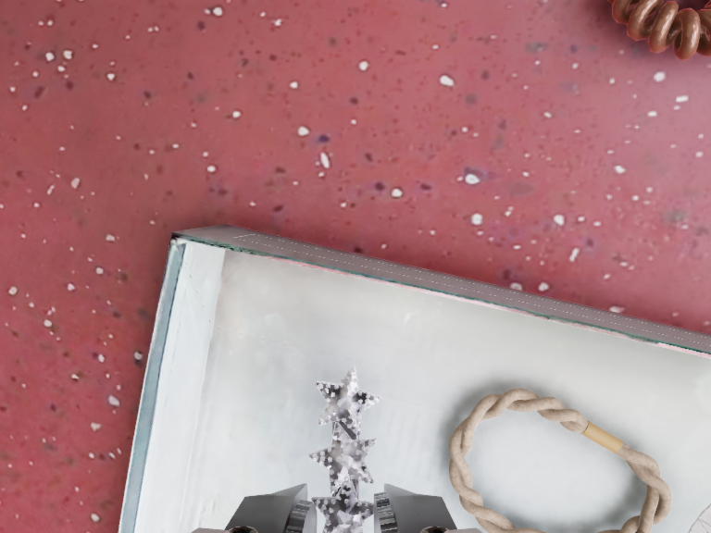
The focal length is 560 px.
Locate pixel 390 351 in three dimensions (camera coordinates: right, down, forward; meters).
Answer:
(0.011, 0.027, 0.180)

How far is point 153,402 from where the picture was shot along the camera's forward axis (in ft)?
0.534

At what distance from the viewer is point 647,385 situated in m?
0.166

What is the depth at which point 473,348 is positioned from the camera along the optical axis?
0.175 meters

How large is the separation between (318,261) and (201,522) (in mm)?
116

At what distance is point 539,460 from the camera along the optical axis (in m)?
0.175

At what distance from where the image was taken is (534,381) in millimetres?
172

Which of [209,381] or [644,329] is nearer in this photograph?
[644,329]

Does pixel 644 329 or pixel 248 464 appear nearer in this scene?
pixel 644 329

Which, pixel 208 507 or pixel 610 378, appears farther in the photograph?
pixel 208 507

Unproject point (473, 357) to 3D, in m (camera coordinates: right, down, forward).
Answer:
(0.037, 0.029, 0.175)

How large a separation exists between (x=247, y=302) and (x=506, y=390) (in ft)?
0.290

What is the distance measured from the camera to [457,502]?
0.182 meters

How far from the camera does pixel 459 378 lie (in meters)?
0.177

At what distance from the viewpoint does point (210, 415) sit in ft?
0.637

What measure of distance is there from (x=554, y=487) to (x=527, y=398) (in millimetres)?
33

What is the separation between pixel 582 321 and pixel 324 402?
0.290ft
